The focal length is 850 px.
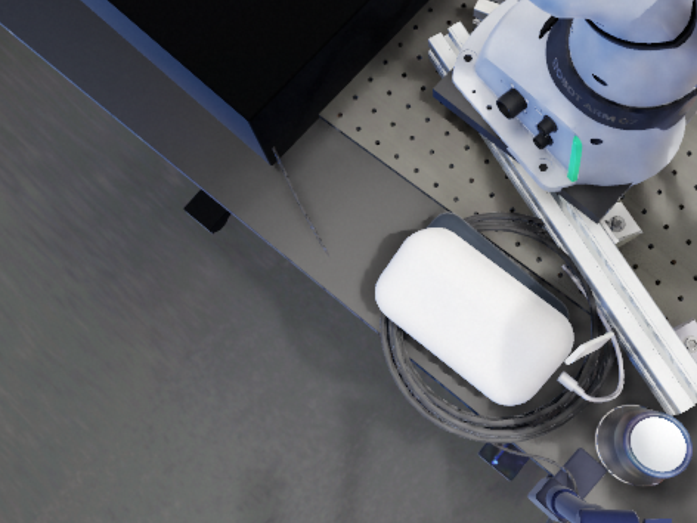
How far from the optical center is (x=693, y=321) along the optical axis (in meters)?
0.803

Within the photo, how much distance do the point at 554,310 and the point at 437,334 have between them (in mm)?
104

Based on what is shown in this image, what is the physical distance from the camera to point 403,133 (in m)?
0.881

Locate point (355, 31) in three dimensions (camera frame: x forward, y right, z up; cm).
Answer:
(82.8, 0.6, 22.3)

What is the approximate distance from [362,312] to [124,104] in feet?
1.151

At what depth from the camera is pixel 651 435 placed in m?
0.727

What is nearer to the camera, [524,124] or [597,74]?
[597,74]

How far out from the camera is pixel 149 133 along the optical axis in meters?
0.918

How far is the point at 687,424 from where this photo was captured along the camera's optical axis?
0.789m

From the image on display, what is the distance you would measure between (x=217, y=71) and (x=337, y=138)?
6.09 inches

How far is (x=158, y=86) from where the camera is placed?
0.931m

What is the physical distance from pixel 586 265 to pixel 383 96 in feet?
0.902

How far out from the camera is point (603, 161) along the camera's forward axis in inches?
29.39

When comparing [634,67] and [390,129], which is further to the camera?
[390,129]

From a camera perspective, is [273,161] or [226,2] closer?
[226,2]

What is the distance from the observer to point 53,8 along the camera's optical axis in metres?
0.970

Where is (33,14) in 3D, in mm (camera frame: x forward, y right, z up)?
(971, -359, 282)
